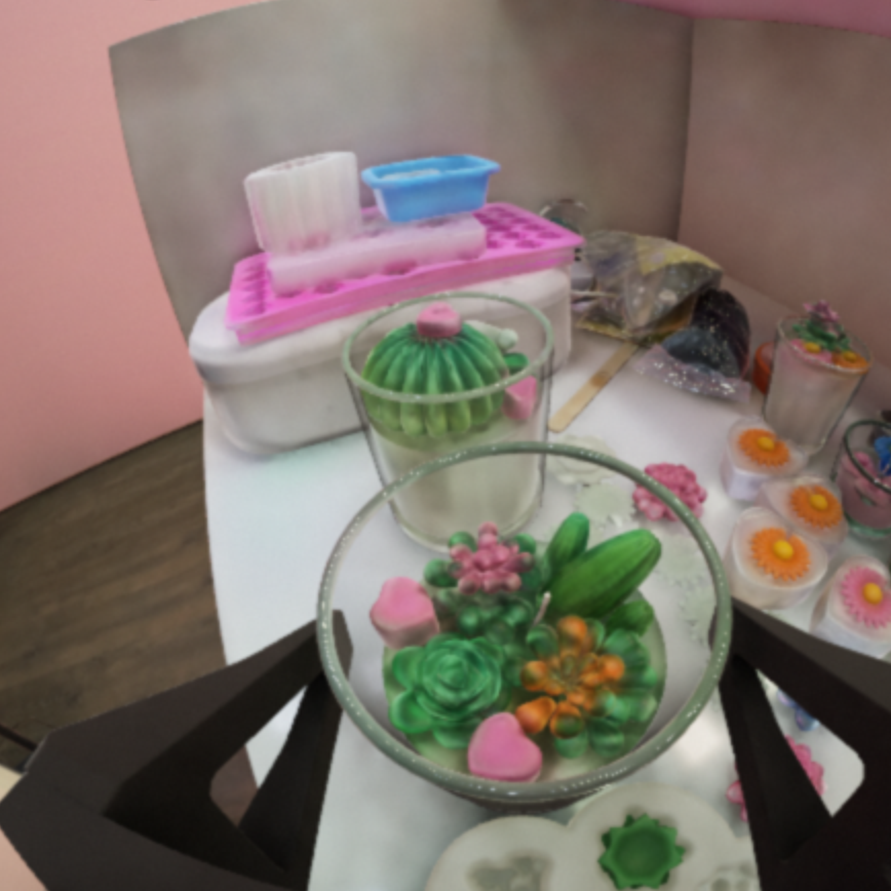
Q: how far ahead of the gripper tips is the white ribbed cylindrical mold at (319, 202) along its axis
Roughly is fine. Don't use digits.
A: sixteen centimetres
Q: how far ahead of the gripper tips is the white oval box at (308, 401) along its axis
Roughly is fine. Don't use digits.
A: fifteen centimetres
Q: how far ahead of the gripper tips is the clear plastic pouch at (653, 296) along its axis
Roughly is fine. Don't use digits.
A: twenty-five centimetres
